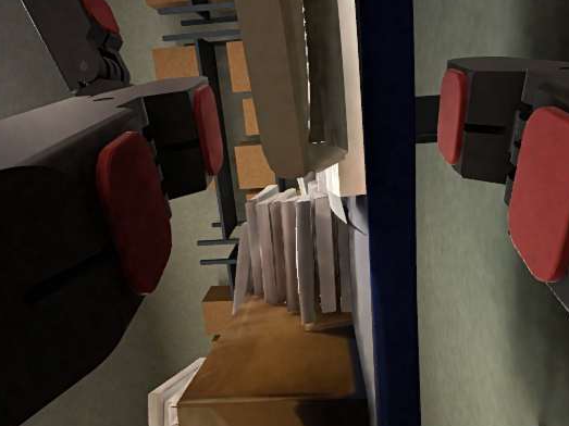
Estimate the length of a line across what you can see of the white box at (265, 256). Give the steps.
Real span ~ 13.9 cm
Edge pixels: (264, 296), (269, 197)
Span in the image = sqrt((269 - 264)**2 + (296 - 197)**2) = 99 px
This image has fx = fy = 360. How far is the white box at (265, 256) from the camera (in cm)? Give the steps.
Distance = focal length * real span / span in the image = 360 * 13.9 / 99 = 50.5 cm
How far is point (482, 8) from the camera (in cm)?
165.9
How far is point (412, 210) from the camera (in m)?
0.23
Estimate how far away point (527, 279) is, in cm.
142.6
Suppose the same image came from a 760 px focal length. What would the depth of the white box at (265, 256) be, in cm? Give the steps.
Distance = focal length * real span / span in the image = 760 * 13.9 / 99 = 106.7 cm
